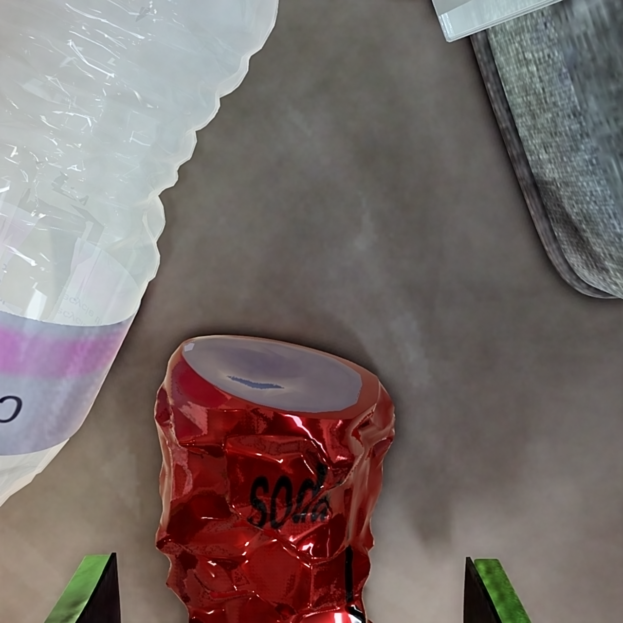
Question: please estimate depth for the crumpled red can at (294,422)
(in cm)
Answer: 13.9

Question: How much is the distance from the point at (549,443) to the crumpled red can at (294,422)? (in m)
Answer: 0.090

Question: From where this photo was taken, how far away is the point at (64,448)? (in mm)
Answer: 196

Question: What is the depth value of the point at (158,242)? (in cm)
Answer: 17.9

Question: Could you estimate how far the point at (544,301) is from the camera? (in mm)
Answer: 183

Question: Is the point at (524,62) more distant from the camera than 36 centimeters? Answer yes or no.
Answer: No.

